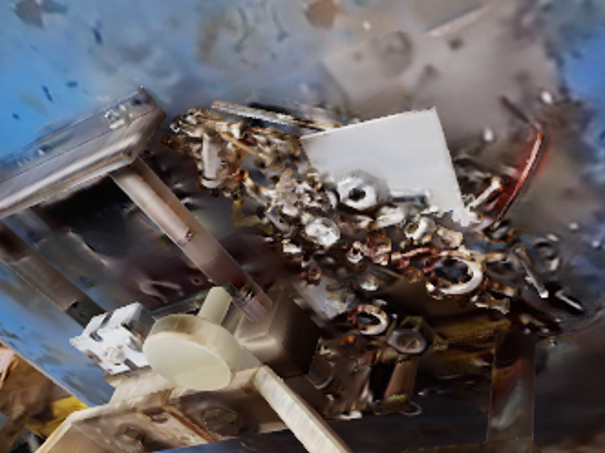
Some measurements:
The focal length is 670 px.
Prompt: How far does the camera sit from the small flat plate @ (417,174)?
Response: About 218 millimetres

Prompt: What distance separates point (479,252) from the small flat plate @ (417,174)?
Response: About 49 millimetres

Prompt: How much distance lies between point (395,207) and point (302,126), point to point?
Response: About 42 millimetres

